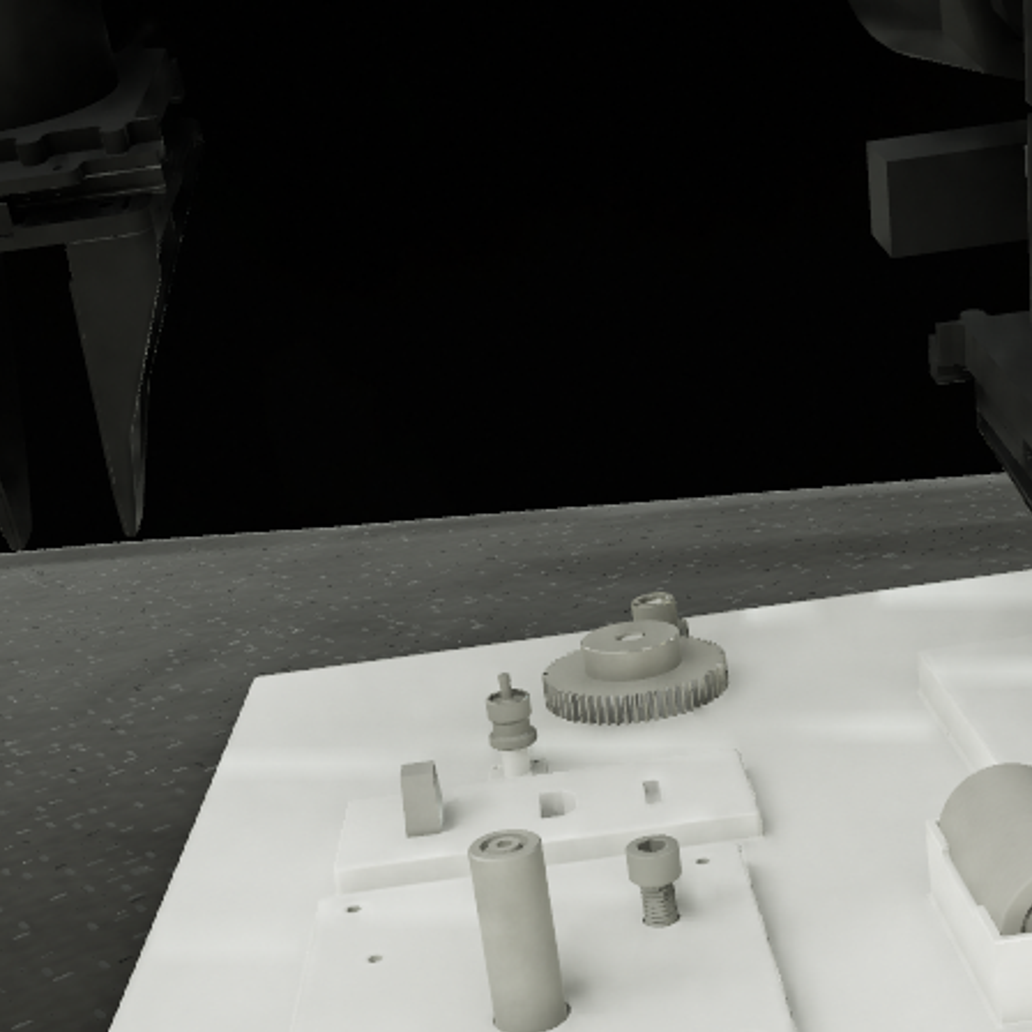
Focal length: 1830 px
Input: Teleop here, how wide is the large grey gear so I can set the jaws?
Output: 6.1 cm
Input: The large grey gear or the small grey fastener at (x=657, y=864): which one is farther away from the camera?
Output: The large grey gear
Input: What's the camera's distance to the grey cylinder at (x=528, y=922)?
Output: 39.1 cm
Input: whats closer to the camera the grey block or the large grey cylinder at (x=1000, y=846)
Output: The large grey cylinder
